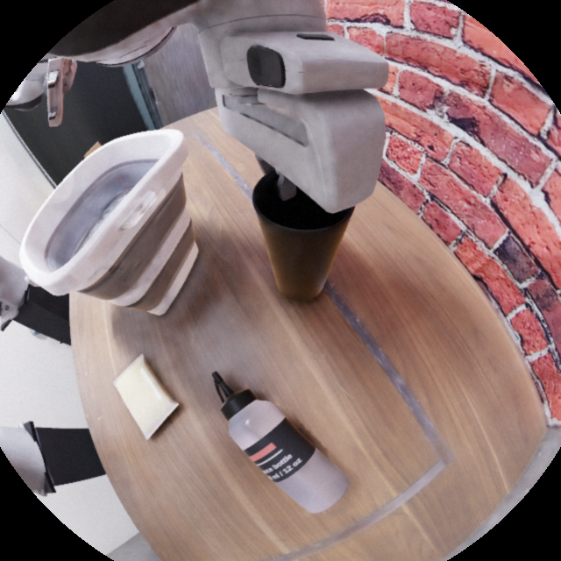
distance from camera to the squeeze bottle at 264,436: 184 mm
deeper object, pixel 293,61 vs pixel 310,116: Pixel 310,116
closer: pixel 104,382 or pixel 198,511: Pixel 198,511
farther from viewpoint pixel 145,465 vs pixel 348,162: Pixel 145,465
